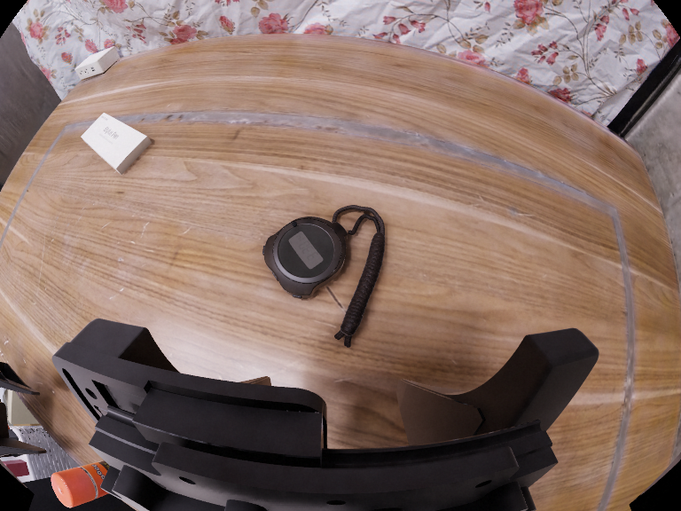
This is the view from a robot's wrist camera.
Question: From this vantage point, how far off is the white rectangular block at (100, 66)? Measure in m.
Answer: about 0.40 meters

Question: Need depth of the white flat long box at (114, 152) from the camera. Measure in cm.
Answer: about 28 centimeters

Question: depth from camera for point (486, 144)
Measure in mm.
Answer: about 298 millimeters

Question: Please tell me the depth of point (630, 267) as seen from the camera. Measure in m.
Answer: about 0.24 meters

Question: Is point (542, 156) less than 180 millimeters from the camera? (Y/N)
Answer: N

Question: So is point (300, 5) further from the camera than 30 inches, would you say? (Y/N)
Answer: N

